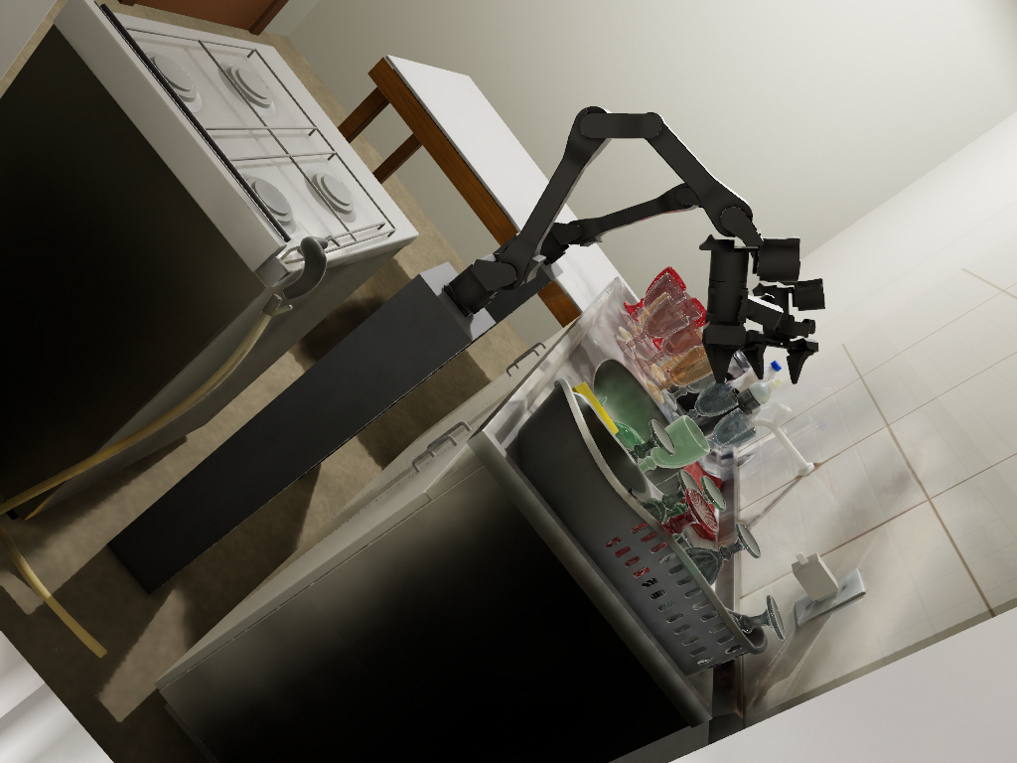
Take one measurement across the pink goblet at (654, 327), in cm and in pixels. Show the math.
True size: about 18.4 cm
Edge pixels: (622, 352), (680, 309)
Size in pixels = sqrt((680 - 622)^2 + (352 - 309)^2) = 72 px
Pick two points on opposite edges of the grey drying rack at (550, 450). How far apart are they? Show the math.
True size: about 45.0 cm
Edge pixels: (535, 410), (727, 660)
Size in pixels = sqrt((727 - 535)^2 + (660 - 410)^2) = 315 px
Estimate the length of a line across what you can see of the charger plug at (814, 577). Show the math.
True size: about 8.5 cm
Edge pixels: (798, 553), (828, 596)
Size in pixels = sqrt((828 - 798)^2 + (596 - 553)^2) = 52 px
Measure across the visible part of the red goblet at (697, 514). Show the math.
True size: about 6.5 cm
Edge pixels: (678, 534), (708, 504)
Size in pixels = sqrt((708 - 678)^2 + (534 - 504)^2) = 42 px
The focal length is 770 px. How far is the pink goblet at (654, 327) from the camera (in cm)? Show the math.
Distance = focal length * true size / size in pixels = 770 * 18.4 / 72 = 196.8 cm
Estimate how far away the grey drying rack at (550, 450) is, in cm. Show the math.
Distance = focal length * true size / size in pixels = 770 * 45.0 / 315 = 110.0 cm
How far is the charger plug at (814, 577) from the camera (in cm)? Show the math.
Distance = focal length * true size / size in pixels = 770 * 8.5 / 52 = 125.9 cm
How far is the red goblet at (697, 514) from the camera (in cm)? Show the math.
Distance = focal length * true size / size in pixels = 770 * 6.5 / 42 = 119.2 cm
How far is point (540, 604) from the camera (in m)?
1.150
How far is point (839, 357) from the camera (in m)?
2.134
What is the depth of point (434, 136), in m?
2.380
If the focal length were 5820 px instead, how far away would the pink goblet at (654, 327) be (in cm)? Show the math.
Distance = focal length * true size / size in pixels = 5820 * 18.4 / 72 = 1487.3 cm
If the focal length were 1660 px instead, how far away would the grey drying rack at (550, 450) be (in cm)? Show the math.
Distance = focal length * true size / size in pixels = 1660 * 45.0 / 315 = 237.1 cm
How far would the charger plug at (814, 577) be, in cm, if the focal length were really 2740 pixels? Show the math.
Distance = focal length * true size / size in pixels = 2740 * 8.5 / 52 = 447.9 cm
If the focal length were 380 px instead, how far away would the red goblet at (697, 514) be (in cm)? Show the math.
Distance = focal length * true size / size in pixels = 380 * 6.5 / 42 = 58.8 cm
